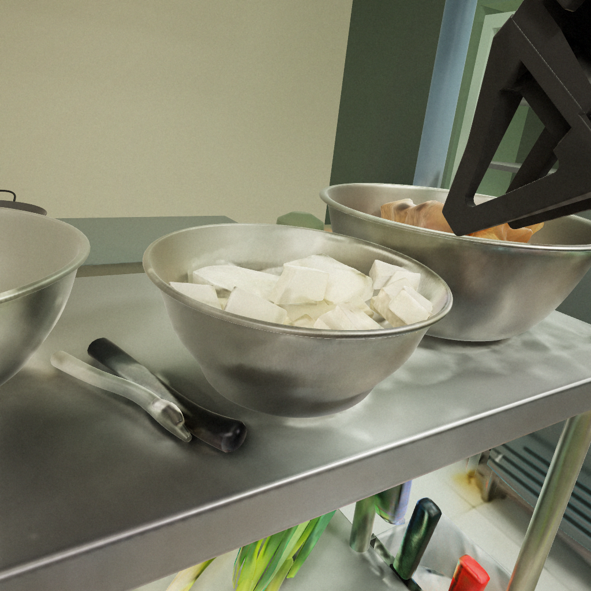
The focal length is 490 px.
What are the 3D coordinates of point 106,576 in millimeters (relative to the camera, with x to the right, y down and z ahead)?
(-73, 109, 191)

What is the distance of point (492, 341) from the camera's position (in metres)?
0.40

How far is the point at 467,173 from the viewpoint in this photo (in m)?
0.20

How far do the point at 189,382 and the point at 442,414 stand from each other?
153 mm

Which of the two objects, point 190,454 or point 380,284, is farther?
point 380,284

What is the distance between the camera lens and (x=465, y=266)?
0.32m

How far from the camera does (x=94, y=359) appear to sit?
0.31m

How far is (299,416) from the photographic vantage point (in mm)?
261

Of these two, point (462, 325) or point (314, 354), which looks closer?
point (314, 354)

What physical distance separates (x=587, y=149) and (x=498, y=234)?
0.573 feet

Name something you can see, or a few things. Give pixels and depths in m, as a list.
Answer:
- green onion [247, 574]: 0.653 m
- tofu cube [310, 288]: 0.290 m
- black handled knife [416, 531]: 0.687 m

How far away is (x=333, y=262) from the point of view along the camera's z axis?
1.083ft

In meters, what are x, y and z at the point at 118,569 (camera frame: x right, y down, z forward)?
(-0.069, 0.107, 0.193)

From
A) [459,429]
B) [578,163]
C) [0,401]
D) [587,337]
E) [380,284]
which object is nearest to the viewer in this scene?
[578,163]

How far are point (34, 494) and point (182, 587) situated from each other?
1.731 ft

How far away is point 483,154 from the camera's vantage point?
193mm

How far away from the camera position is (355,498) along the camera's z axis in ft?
0.84

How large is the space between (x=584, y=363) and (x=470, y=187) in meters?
0.25
